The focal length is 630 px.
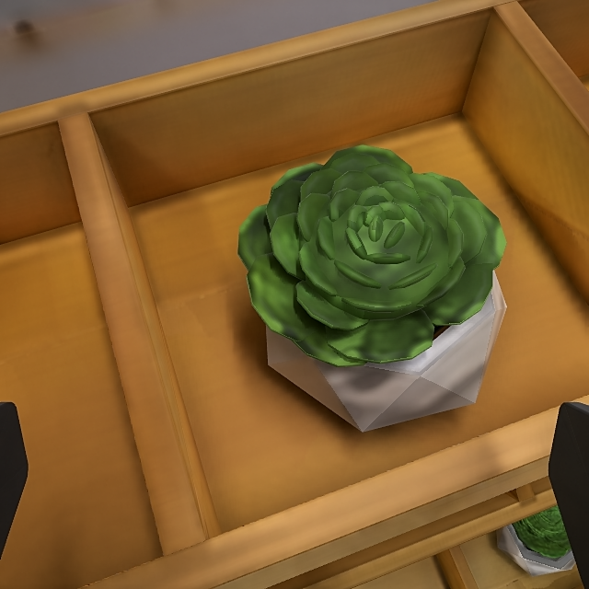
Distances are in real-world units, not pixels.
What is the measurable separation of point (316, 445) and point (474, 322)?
2.16 inches

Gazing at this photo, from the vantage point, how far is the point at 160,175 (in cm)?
20.3

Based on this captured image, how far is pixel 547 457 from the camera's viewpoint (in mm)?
130

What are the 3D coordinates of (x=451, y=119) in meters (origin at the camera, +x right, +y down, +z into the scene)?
(0.057, -0.063, 0.228)

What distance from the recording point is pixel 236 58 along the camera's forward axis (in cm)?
18.1

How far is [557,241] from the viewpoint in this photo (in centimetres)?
19.7

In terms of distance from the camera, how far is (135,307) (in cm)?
14.3

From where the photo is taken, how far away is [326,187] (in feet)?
0.509

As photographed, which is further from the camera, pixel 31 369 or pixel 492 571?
pixel 492 571

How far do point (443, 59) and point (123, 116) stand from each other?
0.102m

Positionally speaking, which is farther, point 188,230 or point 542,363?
point 188,230

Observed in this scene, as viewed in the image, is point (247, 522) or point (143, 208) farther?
point (143, 208)

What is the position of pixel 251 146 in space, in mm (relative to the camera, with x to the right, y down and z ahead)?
(-14, -48, 206)

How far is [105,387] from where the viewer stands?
18.1cm

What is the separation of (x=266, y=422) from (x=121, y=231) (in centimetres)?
6.5

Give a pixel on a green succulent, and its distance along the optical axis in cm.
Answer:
(345, 264), 14.1 cm

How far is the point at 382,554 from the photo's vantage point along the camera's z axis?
28.4cm

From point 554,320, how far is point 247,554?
12.0 cm
